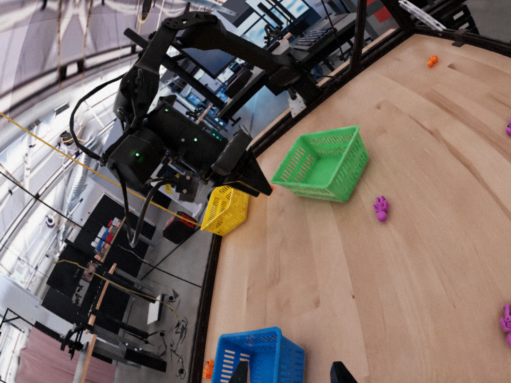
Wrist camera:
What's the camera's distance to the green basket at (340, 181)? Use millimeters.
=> 324 millimetres
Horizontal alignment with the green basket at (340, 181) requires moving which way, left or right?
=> right
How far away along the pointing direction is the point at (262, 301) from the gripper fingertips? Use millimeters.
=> 215 millimetres
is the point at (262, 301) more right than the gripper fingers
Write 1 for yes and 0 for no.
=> 0
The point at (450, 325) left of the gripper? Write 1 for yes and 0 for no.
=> 0
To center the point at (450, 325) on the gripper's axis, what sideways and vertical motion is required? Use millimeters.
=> right by 148 millimetres, then down by 43 millimetres
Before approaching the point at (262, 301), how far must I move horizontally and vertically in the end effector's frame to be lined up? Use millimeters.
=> left by 22 millimetres, then down by 156 millimetres
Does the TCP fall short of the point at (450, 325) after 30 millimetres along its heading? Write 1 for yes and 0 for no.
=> 1
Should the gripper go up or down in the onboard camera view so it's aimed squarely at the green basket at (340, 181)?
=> up
